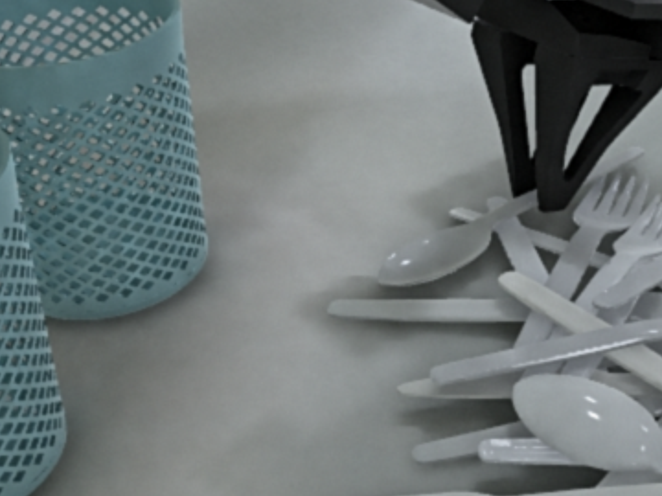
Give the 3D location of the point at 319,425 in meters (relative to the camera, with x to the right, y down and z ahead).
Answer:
(-0.004, 0.061, 0.446)

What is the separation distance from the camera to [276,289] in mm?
518

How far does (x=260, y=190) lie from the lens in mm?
585

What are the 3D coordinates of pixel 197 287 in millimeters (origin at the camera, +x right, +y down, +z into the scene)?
(-53, 16, 523)

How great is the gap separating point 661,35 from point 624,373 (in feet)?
0.476

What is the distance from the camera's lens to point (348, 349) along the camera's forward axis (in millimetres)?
480

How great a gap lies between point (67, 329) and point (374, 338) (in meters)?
0.119

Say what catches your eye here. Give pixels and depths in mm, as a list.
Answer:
- blue cup [2,467]: 414 mm

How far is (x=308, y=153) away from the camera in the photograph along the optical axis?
61.0 cm

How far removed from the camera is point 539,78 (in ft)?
1.629

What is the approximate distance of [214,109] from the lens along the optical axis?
65.6cm

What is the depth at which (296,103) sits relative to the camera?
2.147 feet

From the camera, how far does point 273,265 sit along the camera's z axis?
532 millimetres
